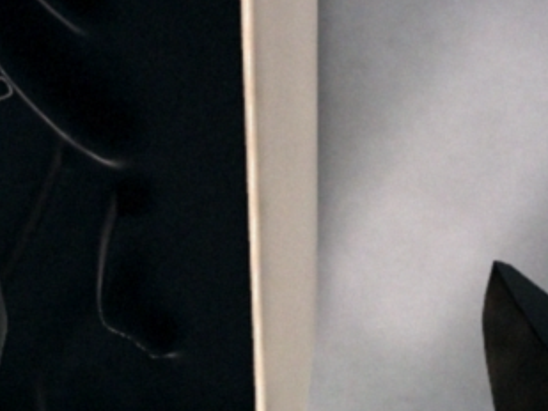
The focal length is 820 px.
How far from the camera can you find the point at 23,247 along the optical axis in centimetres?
37.3

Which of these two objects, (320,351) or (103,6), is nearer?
(103,6)

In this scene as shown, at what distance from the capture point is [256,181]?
0.636ft

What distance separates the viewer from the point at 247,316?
357 mm

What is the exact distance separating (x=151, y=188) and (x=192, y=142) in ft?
0.111

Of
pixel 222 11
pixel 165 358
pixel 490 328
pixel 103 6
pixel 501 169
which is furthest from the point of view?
pixel 501 169

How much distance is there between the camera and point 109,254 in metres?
0.356

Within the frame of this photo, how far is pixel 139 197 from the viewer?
13.85 inches

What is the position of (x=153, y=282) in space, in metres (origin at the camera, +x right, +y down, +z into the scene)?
(-0.055, 0.035, 0.374)

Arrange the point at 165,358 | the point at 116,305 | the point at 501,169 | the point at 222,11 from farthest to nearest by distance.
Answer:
the point at 501,169
the point at 165,358
the point at 116,305
the point at 222,11

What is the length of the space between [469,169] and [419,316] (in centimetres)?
9.5

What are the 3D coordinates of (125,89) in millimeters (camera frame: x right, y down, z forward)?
(-62, -48, 341)

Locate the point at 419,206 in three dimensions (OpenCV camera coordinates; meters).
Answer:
(0.079, 0.001, 0.443)

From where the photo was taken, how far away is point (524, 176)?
42.6 centimetres

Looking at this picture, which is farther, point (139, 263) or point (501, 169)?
point (501, 169)

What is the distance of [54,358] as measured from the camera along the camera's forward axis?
1.307 feet

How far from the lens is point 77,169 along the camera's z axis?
35.0 cm

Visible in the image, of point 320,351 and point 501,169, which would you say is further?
point 320,351

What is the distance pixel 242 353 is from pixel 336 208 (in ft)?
0.389

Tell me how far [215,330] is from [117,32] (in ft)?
0.447

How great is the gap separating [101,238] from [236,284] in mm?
67

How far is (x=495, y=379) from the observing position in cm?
9.4

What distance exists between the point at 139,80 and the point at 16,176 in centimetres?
7.9
